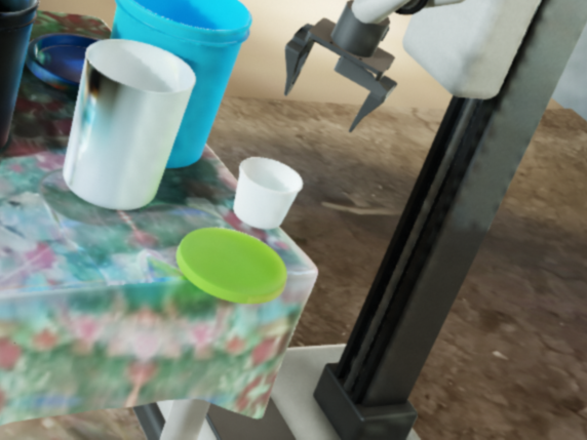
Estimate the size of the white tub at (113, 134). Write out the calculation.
True size ≈ 21.3 cm
Opposite edges: (94, 205), (148, 44)
Size in the image = √((148 - 94)² + (205 - 44)²) = 170 px
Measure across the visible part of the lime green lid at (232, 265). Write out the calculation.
True size ≈ 13.6 cm
Opposite edges: (177, 247), (286, 283)
Size in the image = √((286 - 177)² + (283 - 247)²) = 115 px
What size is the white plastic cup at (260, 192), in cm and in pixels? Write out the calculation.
True size ≈ 7.5 cm
Opposite edges: (237, 189), (294, 198)
Size in the image = √((294 - 237)² + (198 - 189)²) = 58 px
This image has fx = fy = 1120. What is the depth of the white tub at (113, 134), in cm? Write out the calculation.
Depth = focal length · true size / size in the image = 1120 · 21.3 / 170 = 140.3 cm
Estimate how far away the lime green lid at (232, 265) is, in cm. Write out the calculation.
Depth = focal length · true size / size in the image = 1120 · 13.6 / 115 = 132.5 cm
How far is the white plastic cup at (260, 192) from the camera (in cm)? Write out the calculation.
Depth = focal length · true size / size in the image = 1120 · 7.5 / 58 = 144.8 cm
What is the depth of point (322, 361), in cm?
225.3
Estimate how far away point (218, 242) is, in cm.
136.9
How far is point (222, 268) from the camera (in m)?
1.325
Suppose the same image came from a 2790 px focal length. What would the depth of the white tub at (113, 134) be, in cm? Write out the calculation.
Depth = focal length · true size / size in the image = 2790 · 21.3 / 170 = 349.6 cm
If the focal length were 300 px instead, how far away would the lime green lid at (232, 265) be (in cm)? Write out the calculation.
Depth = focal length · true size / size in the image = 300 · 13.6 / 115 = 35.5 cm
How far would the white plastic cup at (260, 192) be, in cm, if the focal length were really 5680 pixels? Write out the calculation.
Depth = focal length · true size / size in the image = 5680 · 7.5 / 58 = 734.5 cm
